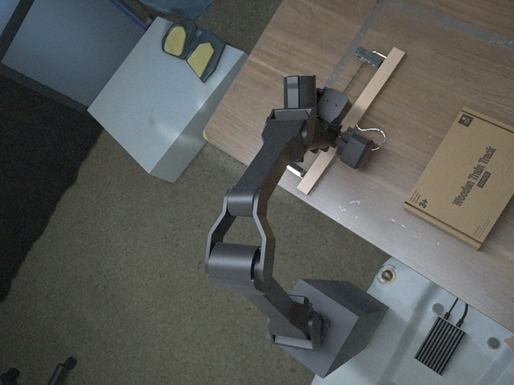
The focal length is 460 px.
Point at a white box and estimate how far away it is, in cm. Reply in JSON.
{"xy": [184, 89], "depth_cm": 196.4}
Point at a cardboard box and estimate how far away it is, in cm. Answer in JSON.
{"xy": [464, 186], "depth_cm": 79.9}
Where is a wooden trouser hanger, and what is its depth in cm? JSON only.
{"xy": [382, 79], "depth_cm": 94.3}
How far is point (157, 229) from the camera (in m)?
2.123
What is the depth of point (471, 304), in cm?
81.6
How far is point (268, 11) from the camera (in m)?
2.115
